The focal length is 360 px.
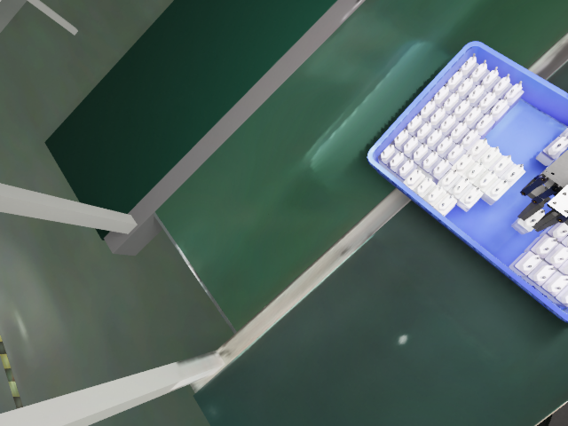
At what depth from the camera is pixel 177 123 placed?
1.014m

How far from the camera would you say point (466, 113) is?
0.706m

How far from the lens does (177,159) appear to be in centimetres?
99.2

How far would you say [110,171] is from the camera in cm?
106.4

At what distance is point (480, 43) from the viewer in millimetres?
694

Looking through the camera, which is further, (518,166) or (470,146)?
(470,146)

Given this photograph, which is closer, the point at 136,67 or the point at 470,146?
the point at 470,146

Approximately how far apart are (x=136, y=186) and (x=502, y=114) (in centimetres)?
90.7

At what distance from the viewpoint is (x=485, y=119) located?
67.5cm

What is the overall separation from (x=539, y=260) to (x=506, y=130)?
26.6 centimetres

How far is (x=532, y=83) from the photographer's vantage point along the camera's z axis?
66.4cm

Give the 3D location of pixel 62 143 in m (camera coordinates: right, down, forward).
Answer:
(-0.708, -0.223, 1.152)

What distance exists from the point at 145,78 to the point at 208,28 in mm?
238

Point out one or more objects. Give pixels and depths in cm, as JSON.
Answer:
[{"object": "white charger", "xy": [522, 227], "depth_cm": 60.4}]

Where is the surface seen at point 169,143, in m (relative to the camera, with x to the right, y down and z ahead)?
(-0.320, -0.195, 1.011)

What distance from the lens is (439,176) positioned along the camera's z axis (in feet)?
2.298

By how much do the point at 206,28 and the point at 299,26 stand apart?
288 mm

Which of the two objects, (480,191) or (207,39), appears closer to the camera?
(480,191)
